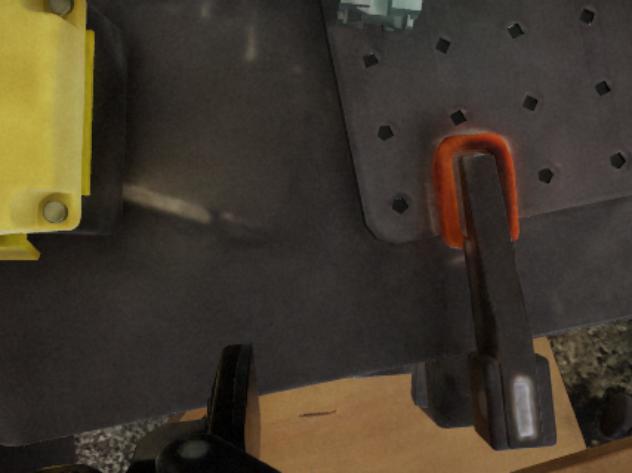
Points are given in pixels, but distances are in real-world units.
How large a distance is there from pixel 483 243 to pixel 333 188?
6.1cm

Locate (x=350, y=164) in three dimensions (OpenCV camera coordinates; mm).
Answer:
(12, -26, 259)

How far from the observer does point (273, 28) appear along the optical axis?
26.0 cm

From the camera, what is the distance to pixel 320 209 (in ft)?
0.85

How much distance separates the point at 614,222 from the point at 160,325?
166 millimetres

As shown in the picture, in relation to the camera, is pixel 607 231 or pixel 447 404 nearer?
pixel 607 231

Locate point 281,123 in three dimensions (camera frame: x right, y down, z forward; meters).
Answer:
(-0.012, -0.040, 0.260)

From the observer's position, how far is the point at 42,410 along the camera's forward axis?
25.6cm

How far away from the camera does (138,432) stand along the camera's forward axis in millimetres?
987

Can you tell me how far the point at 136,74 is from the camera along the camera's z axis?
25.9cm

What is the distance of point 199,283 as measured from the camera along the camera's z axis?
258 mm

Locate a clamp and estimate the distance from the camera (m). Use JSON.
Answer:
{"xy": [502, 411], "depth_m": 0.215}

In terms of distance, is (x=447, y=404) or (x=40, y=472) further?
(x=447, y=404)

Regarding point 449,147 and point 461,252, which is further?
point 461,252

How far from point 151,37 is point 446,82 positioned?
10.5 centimetres

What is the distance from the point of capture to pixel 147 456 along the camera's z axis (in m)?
0.12

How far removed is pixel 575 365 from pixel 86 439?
26.61 inches

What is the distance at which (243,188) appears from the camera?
0.849 ft
